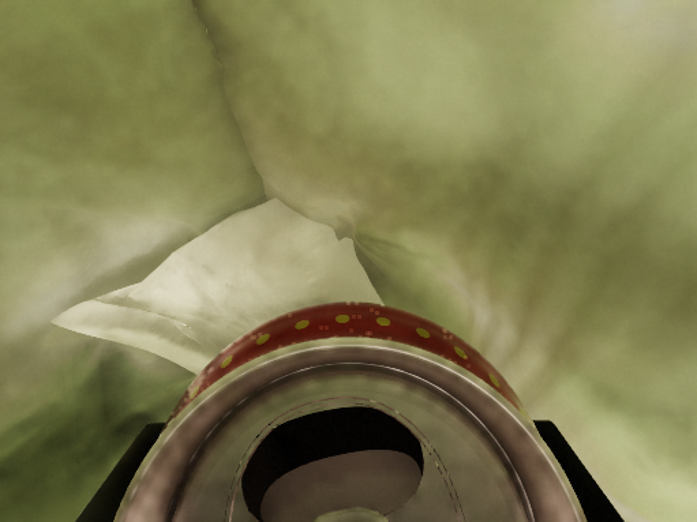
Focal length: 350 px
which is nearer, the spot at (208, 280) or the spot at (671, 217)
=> spot at (671, 217)
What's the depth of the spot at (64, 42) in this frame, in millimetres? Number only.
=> 67
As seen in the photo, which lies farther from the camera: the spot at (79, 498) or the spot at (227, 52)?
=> spot at (79, 498)
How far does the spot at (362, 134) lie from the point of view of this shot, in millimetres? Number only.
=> 84
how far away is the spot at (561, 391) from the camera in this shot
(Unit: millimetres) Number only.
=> 90
